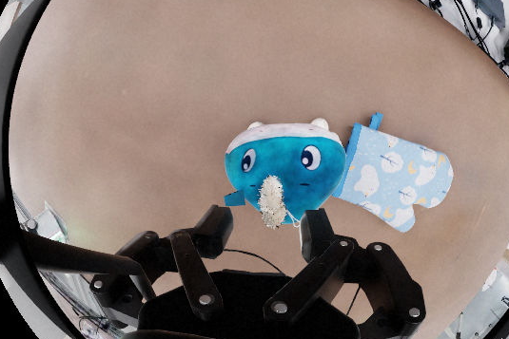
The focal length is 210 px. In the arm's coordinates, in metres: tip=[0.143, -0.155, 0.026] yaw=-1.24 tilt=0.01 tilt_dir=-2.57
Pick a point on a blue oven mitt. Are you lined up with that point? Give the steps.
Blue oven mitt: pixel (416, 170)
Spot straight below the gripper: (268, 209)
Error right in the image ≈ 0.262 m
Error up in the image ≈ -0.006 m, after correcting for the viewing angle (in raw pixels, the point is above the landing spot)
Image right, in the arm's axes = (cos(yaw), sin(yaw)) = (cos(-1.24), sin(-1.24)) = (0.325, -0.946)
Image up, in the arm's axes = (-sin(yaw), cos(yaw)) = (0.946, 0.325)
Move = error right × image right + error up × image up = 0.262 × (0.325, -0.946) + (-0.006) × (0.946, 0.325) = (0.079, -0.250) m
Target = tip + move = (0.143, -0.155) + (0.079, -0.250) = (0.222, -0.405) m
Distance to move = √(0.079² + (-0.250)²) = 0.262 m
Lined up (within 0.02 m)? 0.262 ≥ 0.02, so no
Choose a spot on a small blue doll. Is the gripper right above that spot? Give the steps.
Small blue doll: pixel (263, 163)
Spot straight below the gripper: (268, 209)
Error right in the image ≈ -0.007 m
Error up in the image ≈ 0.037 m
Image right, in the arm's axes = (cos(yaw), sin(yaw)) = (cos(-1.24), sin(-1.24)) = (0.325, -0.946)
Image up, in the arm's axes = (-sin(yaw), cos(yaw)) = (0.946, 0.325)
Move = error right × image right + error up × image up = -0.007 × (0.325, -0.946) + 0.037 × (0.946, 0.325) = (0.033, 0.019) m
Target = tip + move = (0.143, -0.155) + (0.033, 0.019) = (0.176, -0.136) m
Distance to move = √(0.033² + 0.019²) = 0.038 m
Lined up (within 0.02 m)? 0.038 ≥ 0.02, so no
